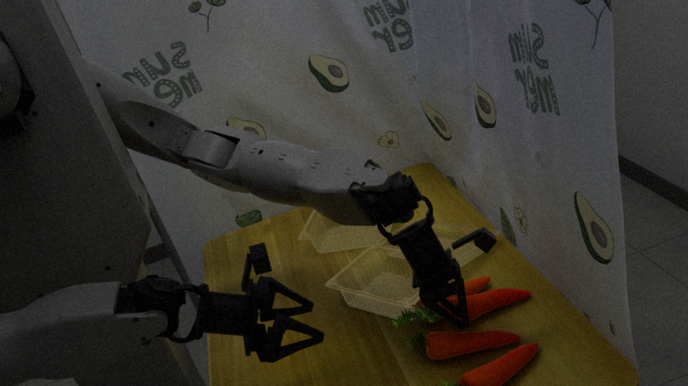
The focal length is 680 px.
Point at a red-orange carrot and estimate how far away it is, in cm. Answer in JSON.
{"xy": [453, 344], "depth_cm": 103.3}
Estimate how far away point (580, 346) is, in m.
1.005
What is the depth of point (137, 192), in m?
1.080
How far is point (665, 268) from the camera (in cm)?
232.2
